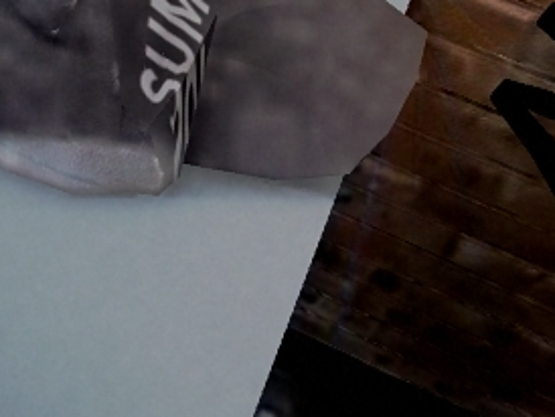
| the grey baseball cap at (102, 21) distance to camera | 0.205 m |
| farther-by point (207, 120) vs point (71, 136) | 0.050 m |
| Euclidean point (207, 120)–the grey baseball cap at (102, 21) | 0.094 m |
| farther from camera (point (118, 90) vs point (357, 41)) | point (357, 41) |
